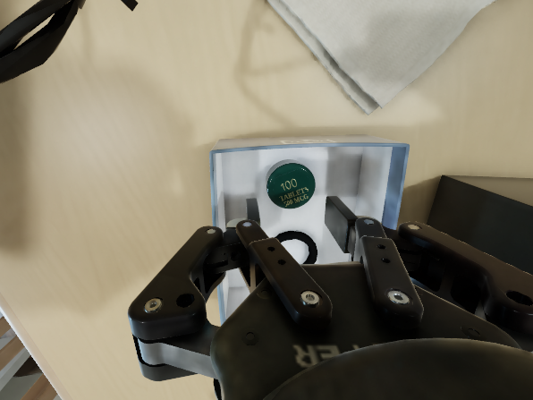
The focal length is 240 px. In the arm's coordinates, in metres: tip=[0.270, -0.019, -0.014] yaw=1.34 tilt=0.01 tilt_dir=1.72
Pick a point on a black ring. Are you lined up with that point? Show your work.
Black ring: pixel (285, 236)
Going straight down, the gripper lands at: (283, 194)
Gap right in the image ≈ 0.004 m
Gap up in the image ≈ -0.045 m
Image right, in the arm's axes = (cos(yaw), sin(yaw)) = (cos(1.34), sin(1.34)) = (0.229, 0.973)
Image up, in the arm's axes = (-sin(yaw), cos(yaw)) = (-0.973, 0.229)
Move = gap right × image right + gap up × image up = 0.004 × (0.229, 0.973) + (-0.045) × (-0.973, 0.229) = (0.045, -0.006) m
Target = tip + move = (0.270, -0.019) + (0.045, -0.006) = (0.315, -0.025) m
Distance to move = √(0.045² + (-0.006)²) = 0.045 m
Lined up (within 0.02 m)? 0.045 ≥ 0.02, so no
